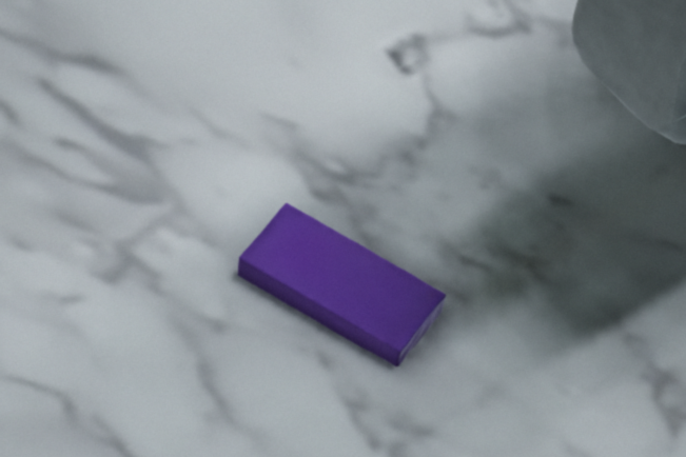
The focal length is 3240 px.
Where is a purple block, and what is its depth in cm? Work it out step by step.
Position in the image: (287, 261)
Edge pixels: (257, 236), (425, 333)
Size in the image = √((425 − 257)² + (333 − 236)²) = 194 px
Real size ≈ 4.4 cm
Distance from the camera = focal length × real size ÷ size in the image = 3240 × 4.4 ÷ 194 = 73.5 cm
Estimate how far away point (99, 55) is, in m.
0.759
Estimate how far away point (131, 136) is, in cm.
74.7
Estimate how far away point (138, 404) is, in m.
0.705
